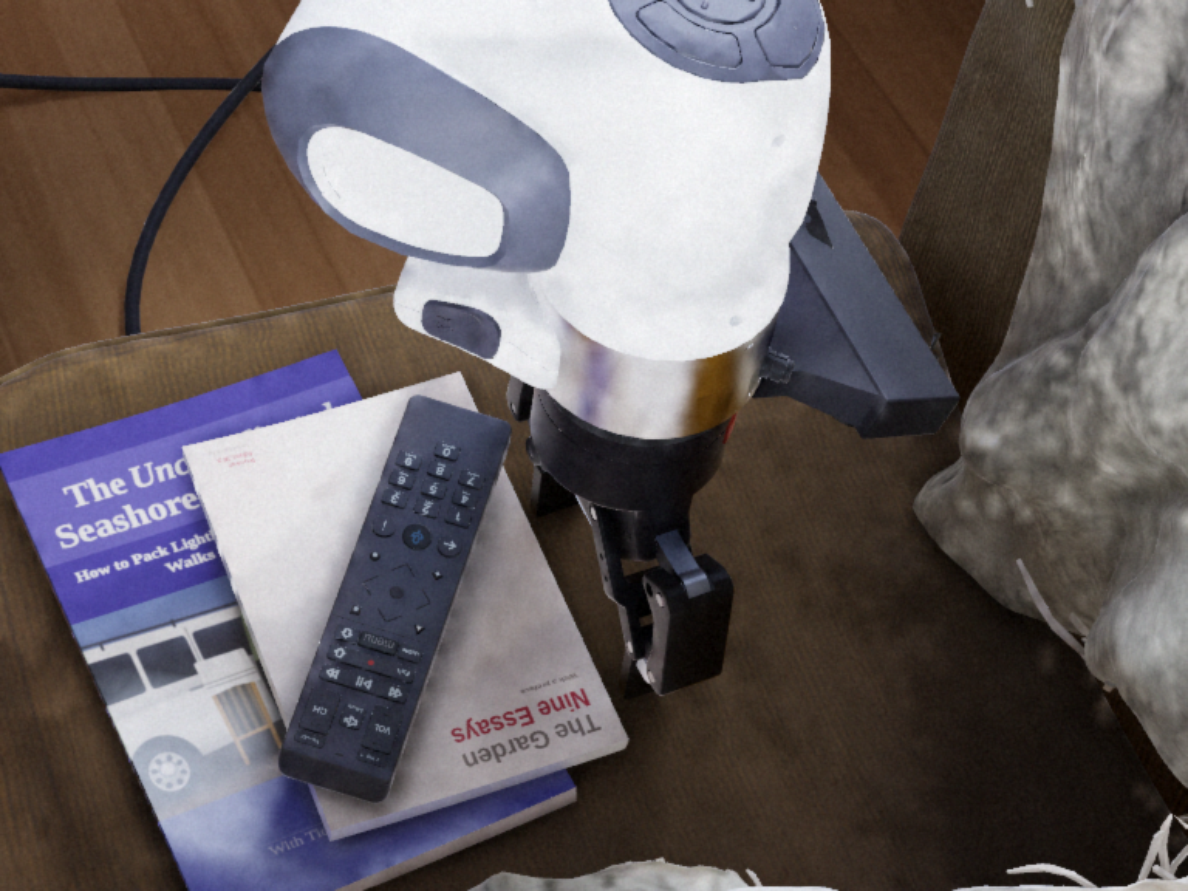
At what distance from the camera does the black remote control appear (cm)?
=> 93.9cm
What's the distance to the blue book seen at x=164, y=593 from the camera position (cm)?
=> 98.2cm
How much jaw opening does the black remote control require (cm)?
=> 4.5cm
how far between the blue book seen at x=164, y=593 and the black remote control seen at x=348, y=678
Use cm.
=> 9.4cm
